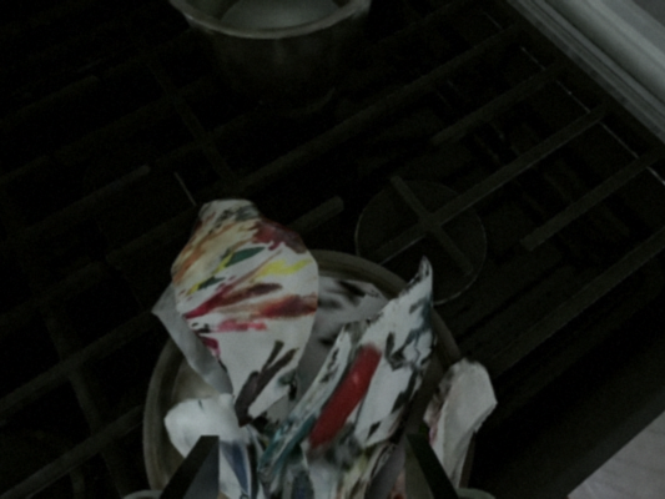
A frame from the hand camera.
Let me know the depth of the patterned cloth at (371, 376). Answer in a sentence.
The patterned cloth at (371, 376) is at a depth of 0.164 m.
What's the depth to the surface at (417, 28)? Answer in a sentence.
Relative to the camera, the surface at (417, 28) sits at a depth of 0.325 m.
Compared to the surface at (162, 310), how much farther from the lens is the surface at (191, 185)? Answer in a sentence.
How much farther the surface at (191, 185) is than the surface at (162, 310) from the camera: 0.119 m.
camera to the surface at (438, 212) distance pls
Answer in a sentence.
In camera coordinates, the surface at (438, 212) has a depth of 0.271 m.
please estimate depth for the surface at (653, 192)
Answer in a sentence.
The z-distance from the camera to the surface at (653, 192) is 0.322 m.
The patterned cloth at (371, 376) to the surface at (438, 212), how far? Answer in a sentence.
Measured point to point, the patterned cloth at (371, 376) and the surface at (438, 212) are 0.147 m apart.
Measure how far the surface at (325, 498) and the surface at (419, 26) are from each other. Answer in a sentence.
Going straight from the surface at (325, 498) to the surface at (419, 26) covers 0.351 m.
